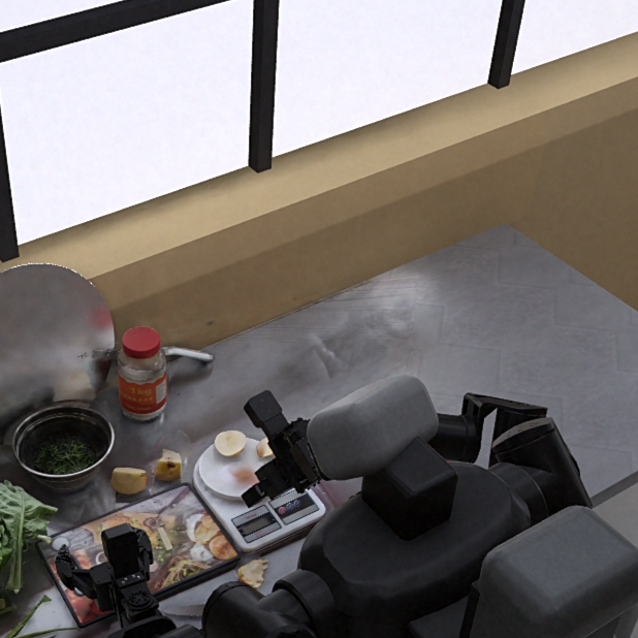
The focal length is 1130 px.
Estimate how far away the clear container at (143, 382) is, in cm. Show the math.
True size ≈ 9.2 cm
Edge pixels: (118, 383), (166, 382)
Size in pixels = sqrt((166 - 118)^2 + (383 - 382)^2) = 48 px
Distance from the camera = focal length * true size / size in pixels = 1130 * 9.2 / 48 = 216.6 cm
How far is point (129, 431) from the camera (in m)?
2.22
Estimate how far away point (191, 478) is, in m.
2.13
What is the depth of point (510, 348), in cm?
240.6
